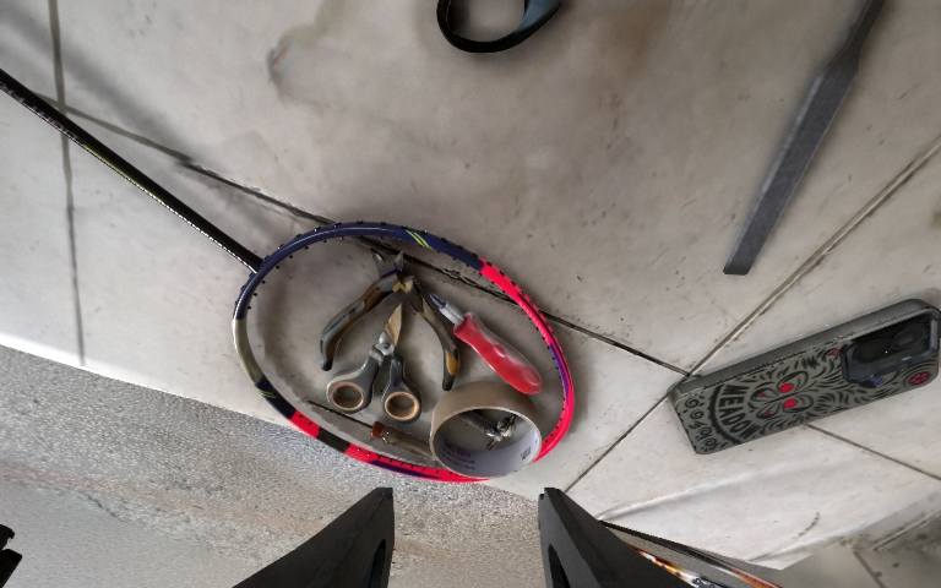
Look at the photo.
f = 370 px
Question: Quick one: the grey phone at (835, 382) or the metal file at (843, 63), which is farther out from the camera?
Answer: the grey phone

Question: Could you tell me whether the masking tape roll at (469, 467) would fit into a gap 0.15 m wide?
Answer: yes

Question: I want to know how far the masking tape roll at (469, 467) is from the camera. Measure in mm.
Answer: 299 mm

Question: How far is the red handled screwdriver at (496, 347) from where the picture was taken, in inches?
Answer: 9.4 in

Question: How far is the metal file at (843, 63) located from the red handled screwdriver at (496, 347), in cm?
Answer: 21.2 cm

